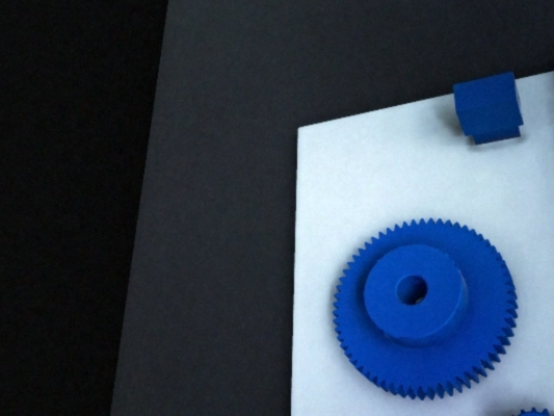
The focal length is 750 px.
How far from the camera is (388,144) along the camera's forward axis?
30.1 cm

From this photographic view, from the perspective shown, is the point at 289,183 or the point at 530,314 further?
the point at 289,183

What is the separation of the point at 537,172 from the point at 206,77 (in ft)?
0.567

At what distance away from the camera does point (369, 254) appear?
0.270 m

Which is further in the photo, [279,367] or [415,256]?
[279,367]

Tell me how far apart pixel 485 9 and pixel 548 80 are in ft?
0.173

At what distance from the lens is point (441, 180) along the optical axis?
0.284 m

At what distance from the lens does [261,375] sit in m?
0.284

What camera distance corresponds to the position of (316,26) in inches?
14.05

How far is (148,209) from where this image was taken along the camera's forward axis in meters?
0.347

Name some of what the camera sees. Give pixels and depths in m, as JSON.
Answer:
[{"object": "blue rectangular block", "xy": [492, 103], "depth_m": 0.259}, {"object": "blue gear", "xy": [440, 262], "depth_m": 0.246}]

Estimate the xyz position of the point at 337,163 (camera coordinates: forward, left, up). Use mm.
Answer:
(307, -25, 18)

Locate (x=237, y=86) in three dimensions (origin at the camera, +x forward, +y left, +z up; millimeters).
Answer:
(360, 19, 58)

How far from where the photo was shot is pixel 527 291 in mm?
251

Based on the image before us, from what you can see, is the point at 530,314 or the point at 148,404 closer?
the point at 530,314

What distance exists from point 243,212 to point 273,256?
0.028 meters

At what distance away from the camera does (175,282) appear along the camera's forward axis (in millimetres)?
321

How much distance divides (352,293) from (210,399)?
7.2cm
